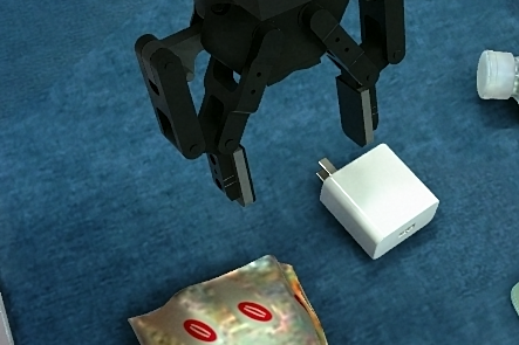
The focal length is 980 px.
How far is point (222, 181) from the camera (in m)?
0.496
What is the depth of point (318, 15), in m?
0.466
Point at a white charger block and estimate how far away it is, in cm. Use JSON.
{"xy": [356, 192], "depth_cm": 57.4}
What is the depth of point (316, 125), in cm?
63.0
